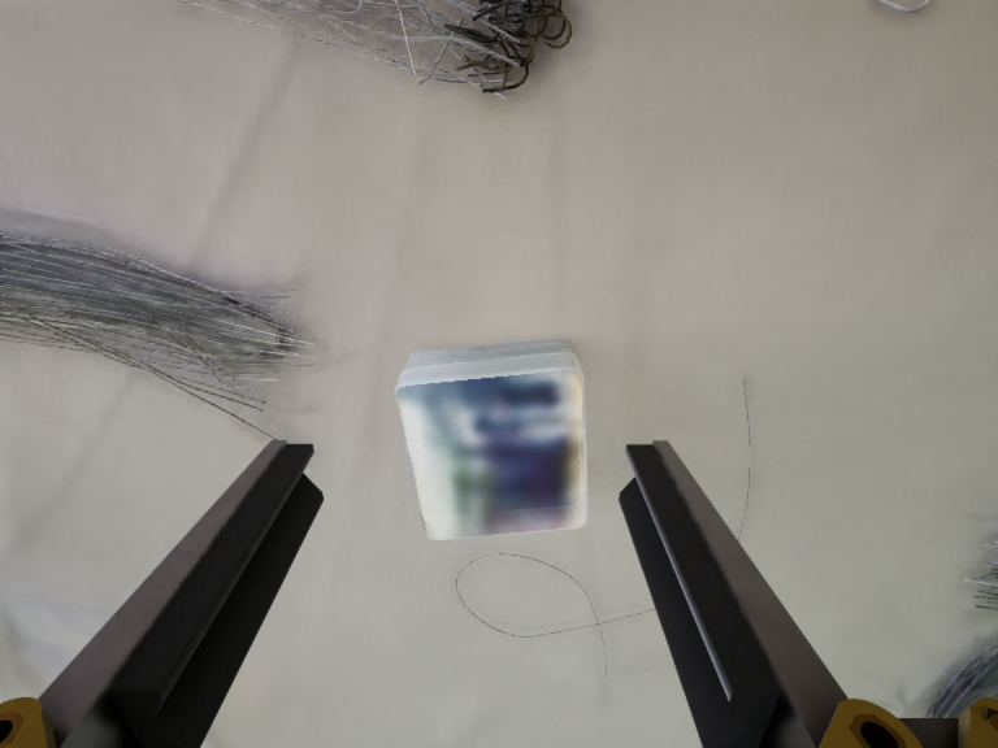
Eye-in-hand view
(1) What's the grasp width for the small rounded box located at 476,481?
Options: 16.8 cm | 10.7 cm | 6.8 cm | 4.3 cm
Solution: 6.8 cm
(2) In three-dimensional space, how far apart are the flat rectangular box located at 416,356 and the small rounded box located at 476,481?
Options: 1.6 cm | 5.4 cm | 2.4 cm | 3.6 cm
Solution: 5.4 cm
